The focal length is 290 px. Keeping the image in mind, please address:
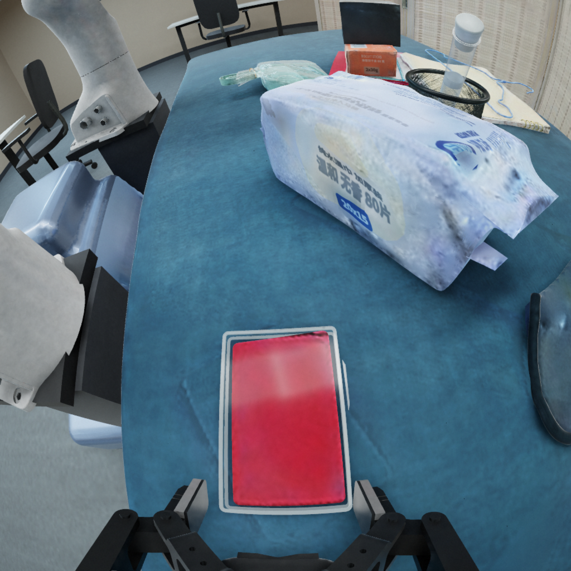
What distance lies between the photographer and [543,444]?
13.2cm

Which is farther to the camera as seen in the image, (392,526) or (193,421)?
(193,421)

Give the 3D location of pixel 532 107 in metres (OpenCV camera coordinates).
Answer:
(0.812, -0.585, 0.593)

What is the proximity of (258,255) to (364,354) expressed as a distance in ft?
0.403

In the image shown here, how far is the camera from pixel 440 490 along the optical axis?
0.449ft

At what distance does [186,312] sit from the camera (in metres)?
0.234

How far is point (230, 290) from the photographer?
0.239 meters

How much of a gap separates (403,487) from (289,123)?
281 millimetres

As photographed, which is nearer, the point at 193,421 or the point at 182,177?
the point at 193,421

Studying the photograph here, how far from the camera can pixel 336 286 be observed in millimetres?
226

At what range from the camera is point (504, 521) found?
11.2cm

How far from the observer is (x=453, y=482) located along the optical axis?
138 mm

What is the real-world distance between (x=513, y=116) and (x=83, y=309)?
66.4 cm

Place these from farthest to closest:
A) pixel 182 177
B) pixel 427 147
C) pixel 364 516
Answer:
pixel 182 177 → pixel 427 147 → pixel 364 516

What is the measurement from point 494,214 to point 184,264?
24.8cm

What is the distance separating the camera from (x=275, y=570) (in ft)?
0.228

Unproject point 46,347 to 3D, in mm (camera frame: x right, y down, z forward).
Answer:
(-211, 55, 195)
